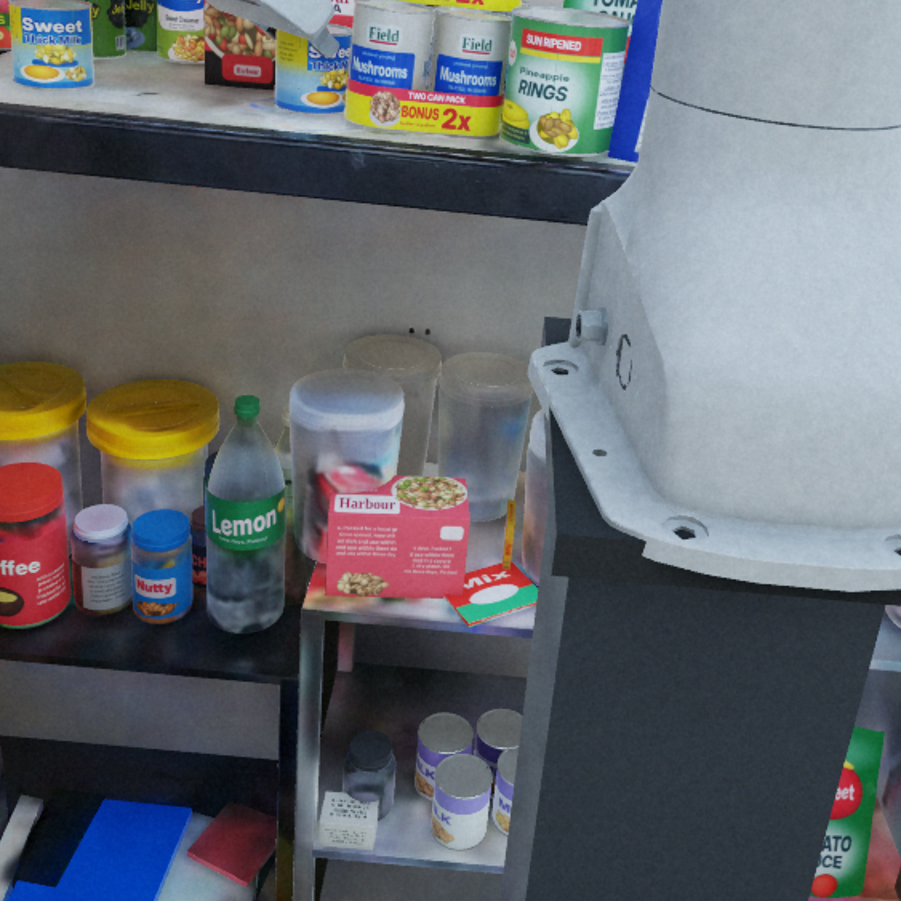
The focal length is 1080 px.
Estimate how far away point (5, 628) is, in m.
1.357
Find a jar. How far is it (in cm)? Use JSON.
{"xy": [36, 386], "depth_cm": 144.3}
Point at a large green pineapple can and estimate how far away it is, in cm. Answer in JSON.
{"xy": [556, 85], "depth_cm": 95.4}
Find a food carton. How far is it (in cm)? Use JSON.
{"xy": [397, 520], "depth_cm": 122.7}
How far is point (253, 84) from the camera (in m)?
1.139
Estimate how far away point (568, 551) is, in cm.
38.5
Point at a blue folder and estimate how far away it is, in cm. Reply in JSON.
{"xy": [125, 845], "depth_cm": 152.7}
